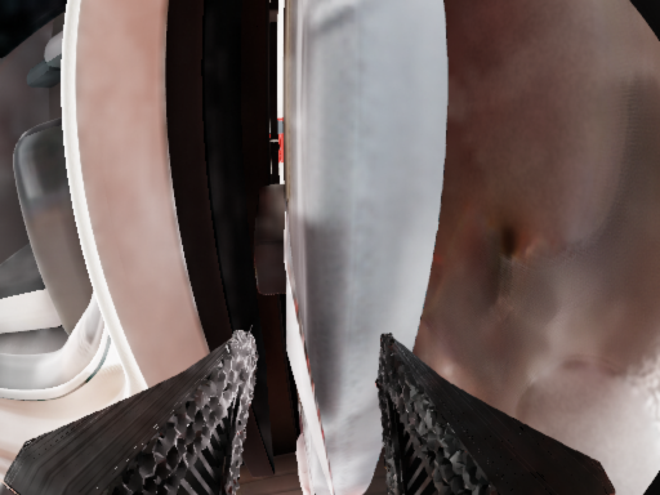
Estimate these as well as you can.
nearer the camera, the thin flat rectangular sheet seen at 295,304 or pixel 570,151	thin flat rectangular sheet seen at 295,304
distance camera to pixel 404,224 (m)	0.097
distance camera to pixel 275,344 (m)	0.551
pixel 128,338 distance from lens (m)	0.158
